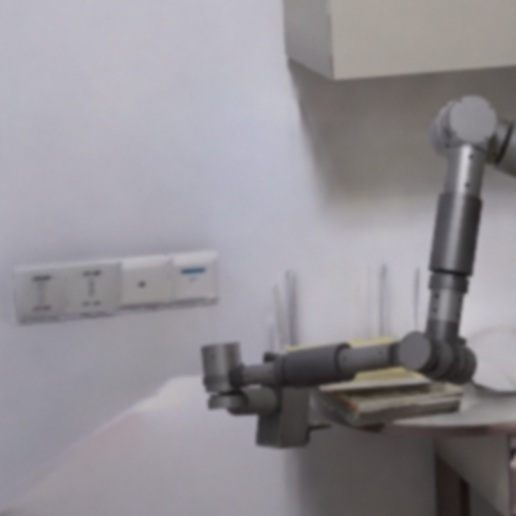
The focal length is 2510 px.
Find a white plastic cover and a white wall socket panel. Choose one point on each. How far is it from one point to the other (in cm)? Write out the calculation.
White plastic cover: pixel (515, 363), depth ≈ 437.2 cm
White wall socket panel: pixel (155, 272), depth ≈ 429.0 cm
Offset across the image ≈ 63.4 cm
Depth offset = 437.2 − 429.0 = 8.2 cm
Total distance = √(offset across the image² + depth offset²) = √(63.4² + 8.2²) = 63.9 cm
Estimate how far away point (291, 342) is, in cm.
441.3
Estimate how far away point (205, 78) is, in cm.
423.7
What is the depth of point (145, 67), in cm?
419.9
